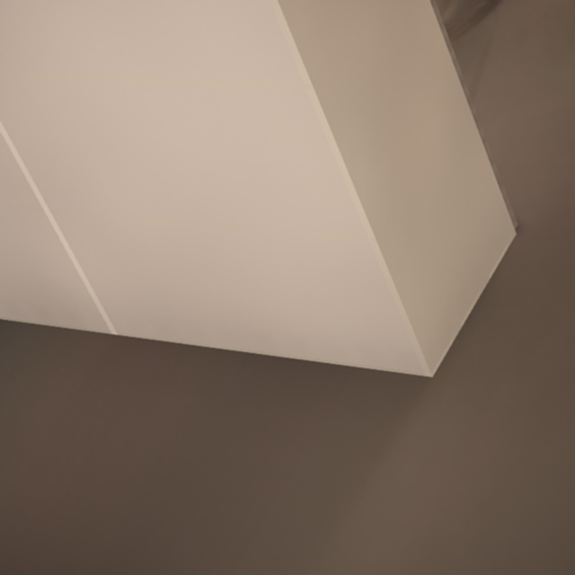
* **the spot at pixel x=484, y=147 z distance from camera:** 4.10m
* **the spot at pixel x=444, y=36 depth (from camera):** 3.92m
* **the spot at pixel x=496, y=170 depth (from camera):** 4.16m
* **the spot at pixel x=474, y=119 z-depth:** 4.06m
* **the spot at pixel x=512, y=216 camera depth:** 4.24m
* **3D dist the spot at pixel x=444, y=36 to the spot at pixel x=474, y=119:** 0.22m
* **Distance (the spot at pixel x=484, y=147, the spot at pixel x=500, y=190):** 0.12m
